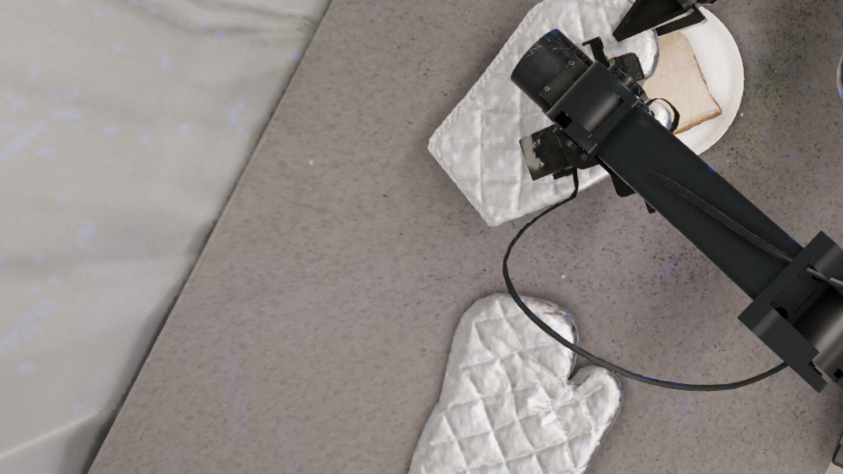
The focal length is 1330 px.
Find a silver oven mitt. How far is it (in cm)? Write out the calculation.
Location: (506, 399)
Edge pixels: (441, 392), (592, 461)
Size in the image = sqrt((592 - 441)**2 + (461 - 392)**2) = 166 px
Physical size ~ 18.4 cm
Depth = focal length * physical size / size in the image = 1330 * 18.4 / 166 = 147.4 cm
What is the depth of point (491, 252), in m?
1.50
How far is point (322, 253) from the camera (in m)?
1.52
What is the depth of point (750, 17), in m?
1.46
